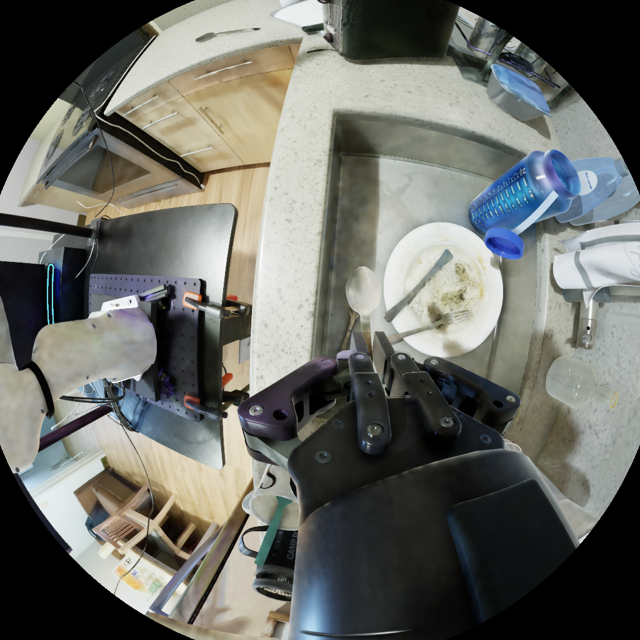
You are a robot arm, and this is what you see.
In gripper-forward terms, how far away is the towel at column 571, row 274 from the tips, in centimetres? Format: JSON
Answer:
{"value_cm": 6.1}
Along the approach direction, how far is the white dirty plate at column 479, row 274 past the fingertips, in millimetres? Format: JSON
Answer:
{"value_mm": 277}
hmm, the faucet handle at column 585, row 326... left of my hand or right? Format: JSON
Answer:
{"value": "right"}
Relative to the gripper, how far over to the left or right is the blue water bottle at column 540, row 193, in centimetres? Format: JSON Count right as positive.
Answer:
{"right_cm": 25.7}
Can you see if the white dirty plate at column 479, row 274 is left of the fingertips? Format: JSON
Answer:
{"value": false}
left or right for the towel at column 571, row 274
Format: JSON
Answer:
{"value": "right"}
